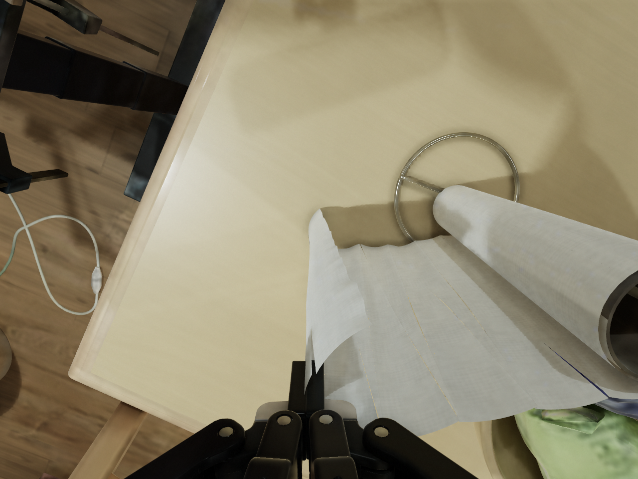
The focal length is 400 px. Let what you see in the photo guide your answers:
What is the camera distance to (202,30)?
3.296ft

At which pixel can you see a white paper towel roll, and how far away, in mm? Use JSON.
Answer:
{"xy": [559, 280], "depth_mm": 168}

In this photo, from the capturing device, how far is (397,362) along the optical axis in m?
0.208

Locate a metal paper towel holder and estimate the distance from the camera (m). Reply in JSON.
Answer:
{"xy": [421, 150], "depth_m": 0.397}

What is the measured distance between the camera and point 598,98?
387 millimetres

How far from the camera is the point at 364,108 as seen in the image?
393 mm

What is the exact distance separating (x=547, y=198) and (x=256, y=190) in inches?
11.80

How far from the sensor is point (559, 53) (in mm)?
378

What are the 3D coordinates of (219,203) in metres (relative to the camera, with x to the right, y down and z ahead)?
(-0.104, -0.037, 0.419)

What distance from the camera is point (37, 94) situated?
1135 millimetres

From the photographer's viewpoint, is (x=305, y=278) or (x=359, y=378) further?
(x=305, y=278)

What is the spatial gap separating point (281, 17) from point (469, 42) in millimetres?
177

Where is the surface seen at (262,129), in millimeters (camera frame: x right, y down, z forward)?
(-56, -109, 400)

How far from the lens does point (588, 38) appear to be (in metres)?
0.374

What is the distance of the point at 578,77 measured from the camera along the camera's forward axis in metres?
0.383

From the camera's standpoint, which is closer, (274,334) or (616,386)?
(616,386)

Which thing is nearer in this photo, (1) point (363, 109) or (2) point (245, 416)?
(1) point (363, 109)

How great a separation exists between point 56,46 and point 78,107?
699mm

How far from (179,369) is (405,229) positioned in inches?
12.08
